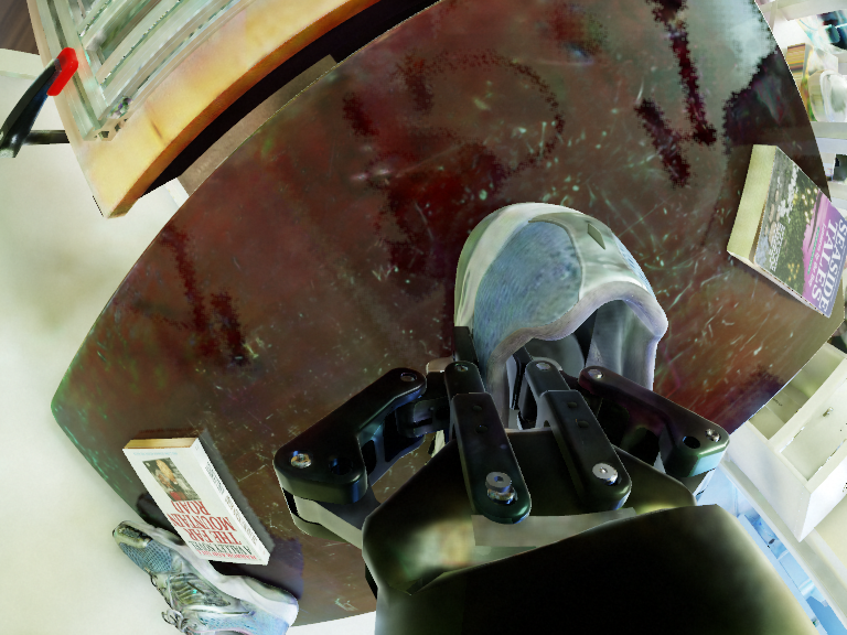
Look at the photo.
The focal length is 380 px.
The left-right offset of the book seen at [808, 255] with respect to the end effector is 31.8cm to the right.
Measured in the wrist cam image, the book seen at [808, 255]'s vertical distance from the end effector's aim line is 5.4cm up.
The distance from the camera to the book seen at [808, 255] is 21.0cm.
